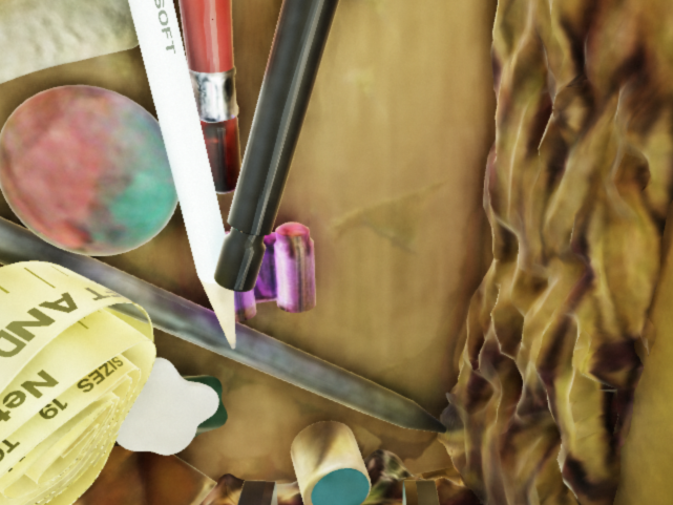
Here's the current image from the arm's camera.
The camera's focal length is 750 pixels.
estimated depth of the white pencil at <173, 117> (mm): 140
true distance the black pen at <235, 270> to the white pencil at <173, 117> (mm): 31
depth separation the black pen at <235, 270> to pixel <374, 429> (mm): 63
